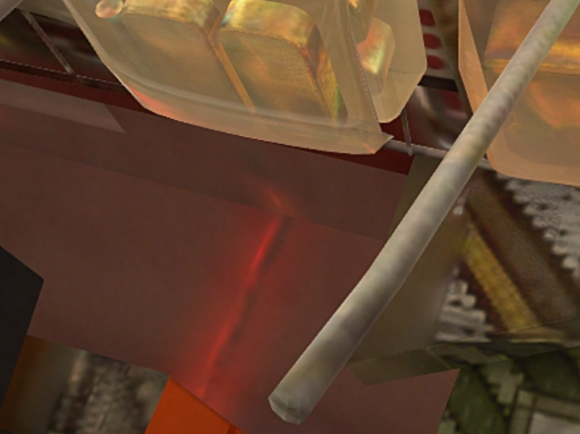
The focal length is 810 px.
**Question:** Give me the difference in range between the wire wall grid located at (116, 87) and the surface at (197, 405), the first being farther.
**Answer:** 152 mm, approximately.

**Question:** how about the surface at (312, 360), is it farther than 140 mm from the camera
**Answer:** No

**Question:** How much deeper does the surface at (559, 232) sit in the image than the surface at (571, 12)?
**Answer:** Close to 226 mm.

